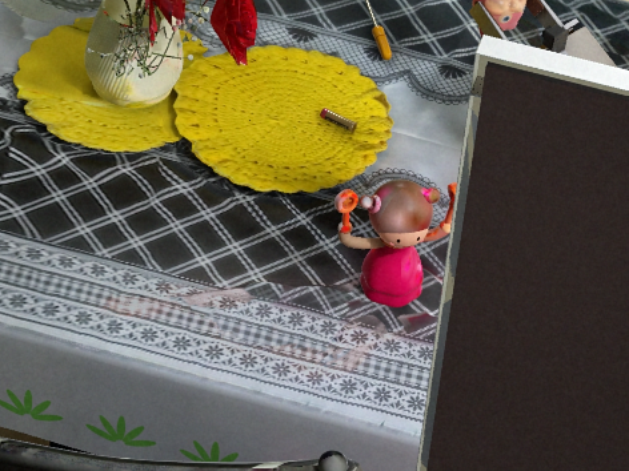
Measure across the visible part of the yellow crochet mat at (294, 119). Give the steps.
Real size ≈ 28.3 cm
Endpoints: (174, 119), (393, 119)
Size in pixels = 393 - 174 = 219 px
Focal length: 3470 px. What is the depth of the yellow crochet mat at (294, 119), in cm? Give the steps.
Depth = focal length · real size / size in pixels = 3470 · 28.3 / 219 = 448.4 cm
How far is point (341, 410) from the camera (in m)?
4.11
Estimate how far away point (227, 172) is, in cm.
439.5
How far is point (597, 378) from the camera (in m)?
3.00
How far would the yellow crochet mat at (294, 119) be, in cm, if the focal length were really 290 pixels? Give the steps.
Depth = focal length · real size / size in pixels = 290 · 28.3 / 219 = 37.5 cm
